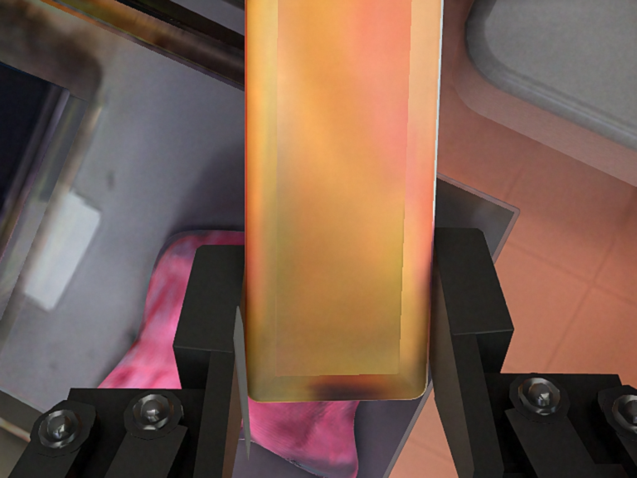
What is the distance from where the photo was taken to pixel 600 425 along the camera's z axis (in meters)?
0.077

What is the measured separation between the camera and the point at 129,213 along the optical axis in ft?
1.162

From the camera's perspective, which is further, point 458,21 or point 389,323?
point 458,21

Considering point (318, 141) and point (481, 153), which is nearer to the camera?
point (318, 141)

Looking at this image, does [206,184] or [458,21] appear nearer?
[206,184]

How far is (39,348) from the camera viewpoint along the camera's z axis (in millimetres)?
364

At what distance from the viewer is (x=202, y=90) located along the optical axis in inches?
13.65

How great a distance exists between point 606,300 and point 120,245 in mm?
730

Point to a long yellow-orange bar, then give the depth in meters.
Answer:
(355, 175), 0.091 meters

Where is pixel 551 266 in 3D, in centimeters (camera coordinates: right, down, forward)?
(30.8, 3.7, 90.6)

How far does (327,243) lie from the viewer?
0.093 meters

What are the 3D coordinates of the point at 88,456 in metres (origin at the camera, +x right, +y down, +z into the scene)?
(-0.027, 0.025, 0.079)

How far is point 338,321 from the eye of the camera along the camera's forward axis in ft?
0.310

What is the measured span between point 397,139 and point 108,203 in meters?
0.290

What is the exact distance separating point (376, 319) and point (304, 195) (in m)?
0.020

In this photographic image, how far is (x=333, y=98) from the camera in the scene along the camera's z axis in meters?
0.090

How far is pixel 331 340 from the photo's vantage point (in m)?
0.095
